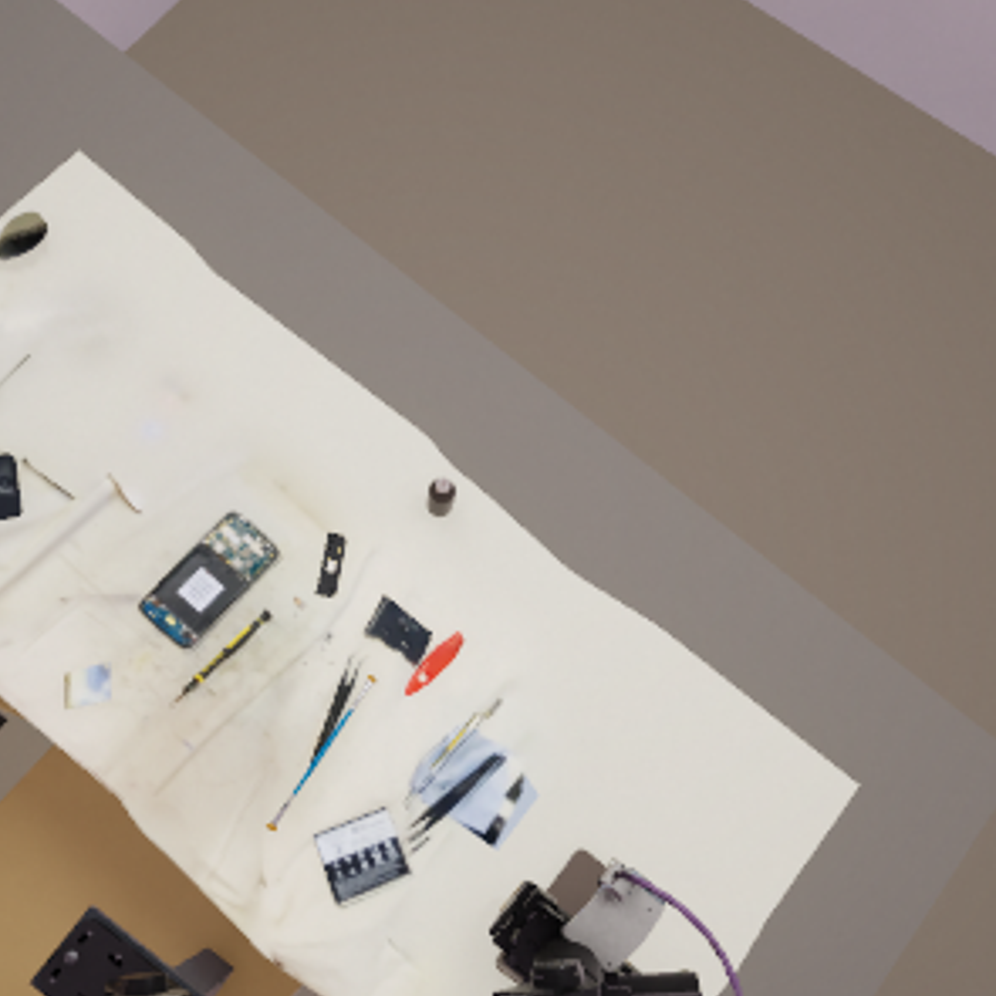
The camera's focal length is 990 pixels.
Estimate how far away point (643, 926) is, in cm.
80.2
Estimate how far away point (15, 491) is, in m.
0.983
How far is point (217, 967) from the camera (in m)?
1.126
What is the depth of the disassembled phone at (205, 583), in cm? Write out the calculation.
Real size ≈ 13.7 cm
Endpoints: (162, 631), (256, 528)
Apparent size = sqrt((256 - 162)^2 + (631 - 528)^2) = 139 px
Distance = focal length * real size / apparent size = 990 * 13.7 / 139 = 97.6 cm
